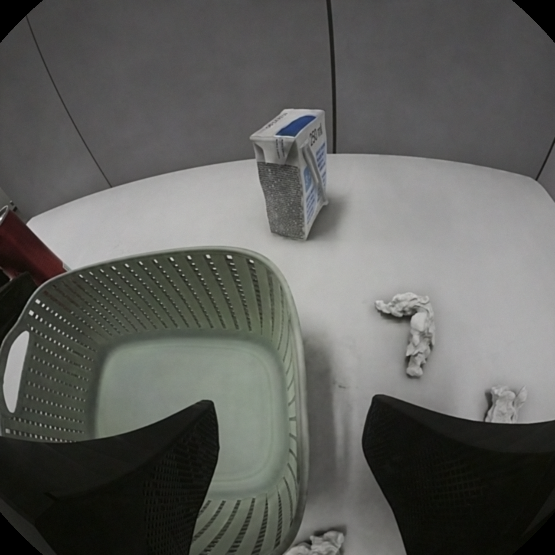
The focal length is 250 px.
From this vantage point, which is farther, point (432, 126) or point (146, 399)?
point (432, 126)

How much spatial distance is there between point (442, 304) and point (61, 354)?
1.095ft

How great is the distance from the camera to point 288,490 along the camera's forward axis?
0.317 ft

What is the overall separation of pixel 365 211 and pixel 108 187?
1.489 feet

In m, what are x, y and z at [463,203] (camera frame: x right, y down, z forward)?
(0.232, -0.092, 0.243)

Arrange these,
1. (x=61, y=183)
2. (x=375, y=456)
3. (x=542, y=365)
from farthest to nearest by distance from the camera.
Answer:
(x=61, y=183), (x=542, y=365), (x=375, y=456)

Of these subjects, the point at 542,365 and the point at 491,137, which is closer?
the point at 542,365

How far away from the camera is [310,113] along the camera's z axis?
17.5cm

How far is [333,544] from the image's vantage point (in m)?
0.089

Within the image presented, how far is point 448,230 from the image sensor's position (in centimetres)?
22.4

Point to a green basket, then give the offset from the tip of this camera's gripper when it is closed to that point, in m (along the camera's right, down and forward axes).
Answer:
[277,473], offset (-0.006, 0.081, 0.056)

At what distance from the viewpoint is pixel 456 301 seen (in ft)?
0.595

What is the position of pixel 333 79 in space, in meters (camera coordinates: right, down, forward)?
(0.068, -0.240, 0.232)

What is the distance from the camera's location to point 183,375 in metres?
0.178

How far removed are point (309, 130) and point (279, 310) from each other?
0.444 ft

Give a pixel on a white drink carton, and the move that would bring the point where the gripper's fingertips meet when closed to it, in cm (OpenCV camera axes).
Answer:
[287, 158], offset (0.2, -13.7, 9.2)

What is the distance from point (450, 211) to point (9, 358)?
64.8cm

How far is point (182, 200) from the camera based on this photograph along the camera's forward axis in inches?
12.25

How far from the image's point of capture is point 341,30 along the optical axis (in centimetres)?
17.5

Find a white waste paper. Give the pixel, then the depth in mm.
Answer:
[419,304], 158 mm
